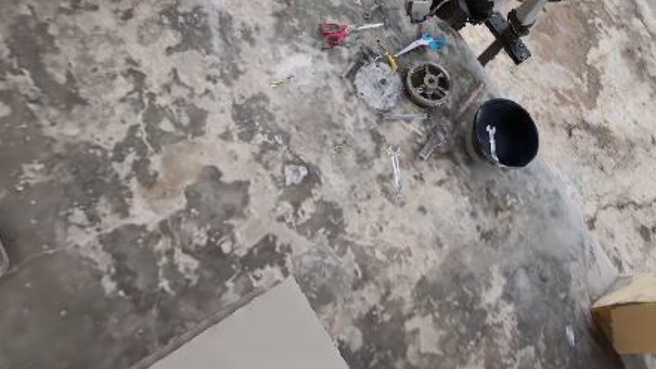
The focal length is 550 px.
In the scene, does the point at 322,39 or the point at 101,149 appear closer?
the point at 101,149

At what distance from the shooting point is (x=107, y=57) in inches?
59.20

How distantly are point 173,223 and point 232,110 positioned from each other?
0.314 m

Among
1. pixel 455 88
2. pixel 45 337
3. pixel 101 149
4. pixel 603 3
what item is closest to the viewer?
pixel 45 337

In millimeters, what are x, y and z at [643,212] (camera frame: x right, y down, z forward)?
(1475, 146, 2318)

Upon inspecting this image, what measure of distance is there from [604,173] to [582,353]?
3.506ft

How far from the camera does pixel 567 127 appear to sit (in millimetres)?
2340

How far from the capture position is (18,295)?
134.1 cm

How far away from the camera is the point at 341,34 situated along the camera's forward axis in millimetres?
1655

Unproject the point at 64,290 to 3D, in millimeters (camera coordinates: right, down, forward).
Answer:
(-498, 199, 1357)

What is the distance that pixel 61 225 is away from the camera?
4.539 ft

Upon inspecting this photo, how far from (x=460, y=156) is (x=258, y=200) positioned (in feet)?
1.950

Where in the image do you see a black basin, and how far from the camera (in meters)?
(503, 113), 1.660 meters

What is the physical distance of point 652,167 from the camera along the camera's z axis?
2.470m

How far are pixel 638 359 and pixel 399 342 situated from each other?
790mm

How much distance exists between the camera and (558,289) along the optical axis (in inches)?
62.93

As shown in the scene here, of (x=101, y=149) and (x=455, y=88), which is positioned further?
(x=455, y=88)

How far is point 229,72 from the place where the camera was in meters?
1.565
